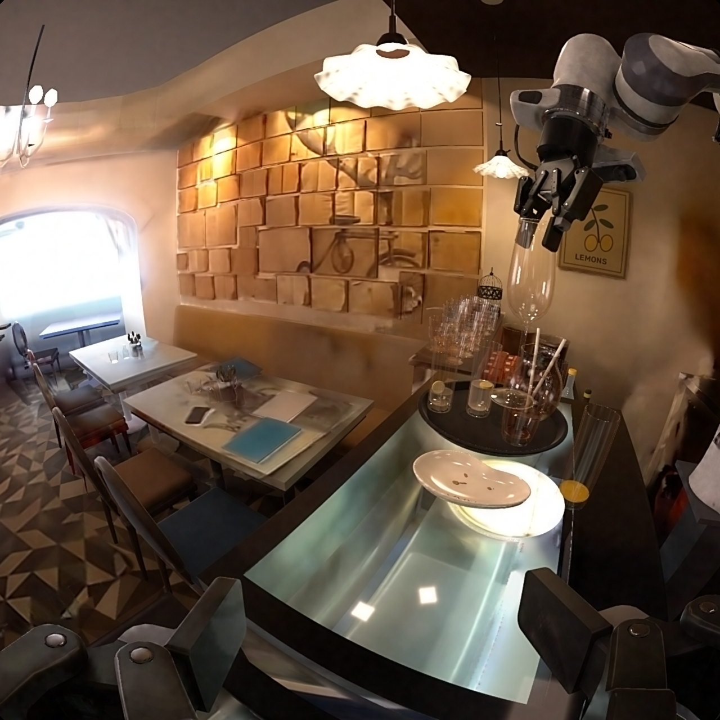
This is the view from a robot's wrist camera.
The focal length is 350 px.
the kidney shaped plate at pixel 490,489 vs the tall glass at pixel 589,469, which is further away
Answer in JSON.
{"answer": "kidney shaped plate"}

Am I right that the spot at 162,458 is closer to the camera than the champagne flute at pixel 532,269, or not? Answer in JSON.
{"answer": false}

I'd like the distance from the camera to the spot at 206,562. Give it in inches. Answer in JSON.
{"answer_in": 42.8}

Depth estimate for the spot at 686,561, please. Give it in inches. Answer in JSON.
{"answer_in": 15.5}

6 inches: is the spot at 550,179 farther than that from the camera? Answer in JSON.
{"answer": true}

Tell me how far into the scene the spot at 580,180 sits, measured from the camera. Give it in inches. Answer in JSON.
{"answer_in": 11.3}

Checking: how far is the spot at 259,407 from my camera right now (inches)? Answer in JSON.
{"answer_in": 66.1}

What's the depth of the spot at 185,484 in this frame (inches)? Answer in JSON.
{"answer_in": 61.0}

